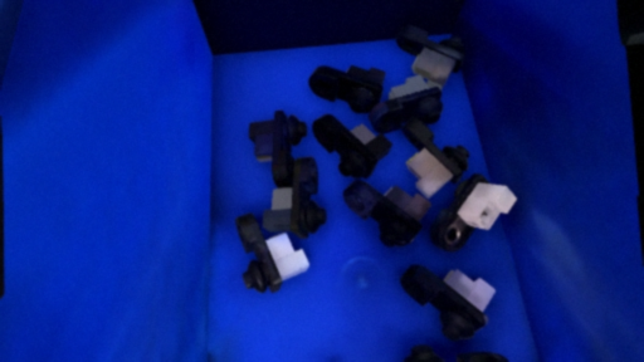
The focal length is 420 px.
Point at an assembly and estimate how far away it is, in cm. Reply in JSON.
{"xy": [381, 118], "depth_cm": 25.3}
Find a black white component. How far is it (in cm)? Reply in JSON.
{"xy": [477, 201], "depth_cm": 22.5}
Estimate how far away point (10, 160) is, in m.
0.091
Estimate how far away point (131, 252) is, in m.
0.143
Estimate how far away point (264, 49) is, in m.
0.295
